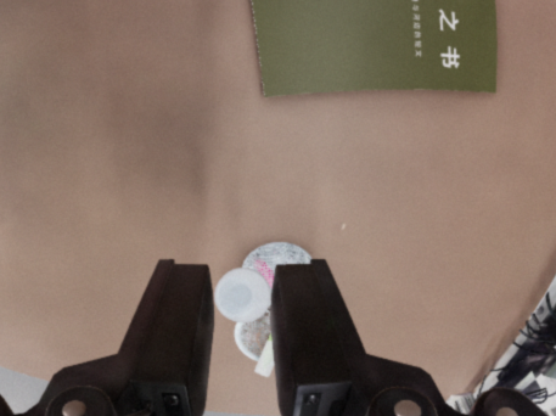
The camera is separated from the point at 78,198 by 32.2 centimetres.
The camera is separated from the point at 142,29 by 25.6 centimetres.
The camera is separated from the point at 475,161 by 33.3 centimetres.
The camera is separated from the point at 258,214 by 34.6 centimetres.
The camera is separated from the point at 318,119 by 30.7 centimetres.
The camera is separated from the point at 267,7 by 25.0 centimetres.
